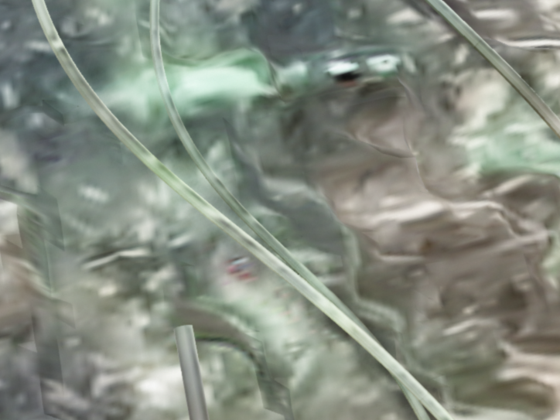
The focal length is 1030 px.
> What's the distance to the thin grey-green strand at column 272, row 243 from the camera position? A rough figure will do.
31 cm
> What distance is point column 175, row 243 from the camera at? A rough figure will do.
32 cm
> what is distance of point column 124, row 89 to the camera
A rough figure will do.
32 cm
